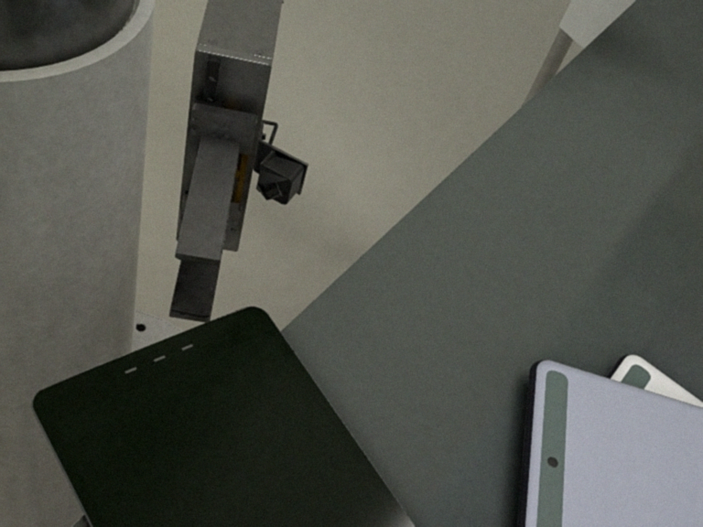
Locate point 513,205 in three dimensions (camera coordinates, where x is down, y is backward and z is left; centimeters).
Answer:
(-4.0, -59.9, -11.1)

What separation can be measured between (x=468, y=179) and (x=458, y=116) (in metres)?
1.288

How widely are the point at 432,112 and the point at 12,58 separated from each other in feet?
4.994

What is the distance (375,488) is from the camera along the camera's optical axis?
0.435 m

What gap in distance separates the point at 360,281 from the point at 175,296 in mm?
109

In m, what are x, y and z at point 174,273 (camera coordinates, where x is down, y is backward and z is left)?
(0.016, -1.432, 0.290)

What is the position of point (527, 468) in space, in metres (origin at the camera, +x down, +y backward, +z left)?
(0.105, -0.447, -0.090)

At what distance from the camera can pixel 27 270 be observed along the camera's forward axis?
18.55 inches

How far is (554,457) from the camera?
0.454 m

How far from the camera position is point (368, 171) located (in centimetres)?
168.9

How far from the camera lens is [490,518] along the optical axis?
0.447m

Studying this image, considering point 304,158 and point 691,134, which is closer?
point 691,134

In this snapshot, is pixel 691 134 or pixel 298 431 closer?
pixel 298 431

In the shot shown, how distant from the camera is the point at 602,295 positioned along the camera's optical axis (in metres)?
0.565

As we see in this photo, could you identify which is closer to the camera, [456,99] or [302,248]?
[302,248]

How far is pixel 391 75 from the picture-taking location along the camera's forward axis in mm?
1896

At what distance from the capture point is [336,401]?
46.9cm

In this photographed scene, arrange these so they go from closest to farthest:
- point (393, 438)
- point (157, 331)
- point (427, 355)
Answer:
point (393, 438) < point (427, 355) < point (157, 331)

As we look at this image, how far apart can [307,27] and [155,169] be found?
57.1 cm

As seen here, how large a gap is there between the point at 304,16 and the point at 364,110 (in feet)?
1.027

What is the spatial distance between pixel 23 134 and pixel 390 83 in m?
1.533

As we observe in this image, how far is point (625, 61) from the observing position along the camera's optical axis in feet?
2.448

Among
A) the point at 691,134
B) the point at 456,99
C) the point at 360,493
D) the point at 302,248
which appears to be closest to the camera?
the point at 360,493
